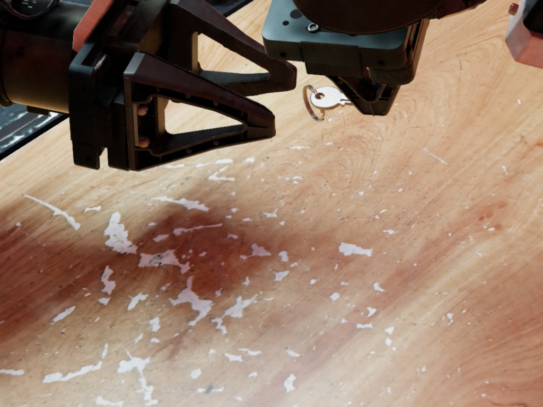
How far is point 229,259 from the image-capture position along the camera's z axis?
2.401 feet

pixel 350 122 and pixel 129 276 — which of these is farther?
pixel 350 122

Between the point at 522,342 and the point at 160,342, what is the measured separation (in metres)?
0.189

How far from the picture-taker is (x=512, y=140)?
787mm

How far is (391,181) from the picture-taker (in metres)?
0.769

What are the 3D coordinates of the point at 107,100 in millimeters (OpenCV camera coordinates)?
(-89, -56, 702)

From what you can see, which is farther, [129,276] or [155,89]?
[129,276]

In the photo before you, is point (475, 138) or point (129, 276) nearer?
point (129, 276)

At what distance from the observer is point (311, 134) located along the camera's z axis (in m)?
0.809

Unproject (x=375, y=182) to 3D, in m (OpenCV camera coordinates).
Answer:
(0.061, -0.013, 0.770)

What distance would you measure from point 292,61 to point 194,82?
0.219 meters

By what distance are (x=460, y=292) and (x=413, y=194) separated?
0.083m

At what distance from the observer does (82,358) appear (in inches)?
27.02

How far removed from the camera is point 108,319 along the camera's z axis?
0.706m

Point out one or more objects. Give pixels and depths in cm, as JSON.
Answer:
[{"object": "key", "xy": [336, 95], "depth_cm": 67.9}]

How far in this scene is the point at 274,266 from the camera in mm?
724

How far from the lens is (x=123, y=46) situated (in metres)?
0.663

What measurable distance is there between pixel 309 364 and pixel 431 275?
0.089 metres
